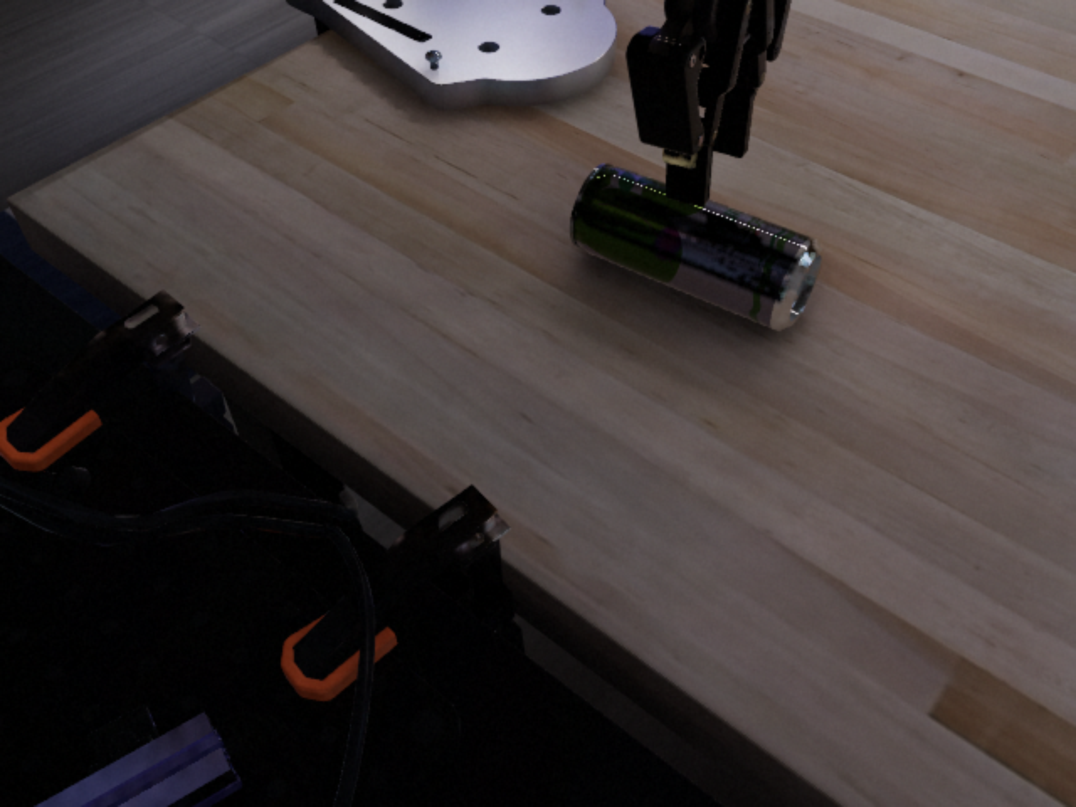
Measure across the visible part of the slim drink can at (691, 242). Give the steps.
Physical size ≈ 14.2 cm
Edges: (577, 197), (811, 290)
Apparent size = √((811 − 577)² + (290 − 197)²) = 252 px
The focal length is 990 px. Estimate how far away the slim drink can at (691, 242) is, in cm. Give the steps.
Distance = focal length × physical size / apparent size = 990 × 14.2 / 252 = 55.8 cm
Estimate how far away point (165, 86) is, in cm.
207.2
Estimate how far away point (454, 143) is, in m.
0.673
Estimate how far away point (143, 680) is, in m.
0.383
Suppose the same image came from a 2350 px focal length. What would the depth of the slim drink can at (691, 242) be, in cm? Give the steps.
Distance = focal length × physical size / apparent size = 2350 × 14.2 / 252 = 132.4 cm
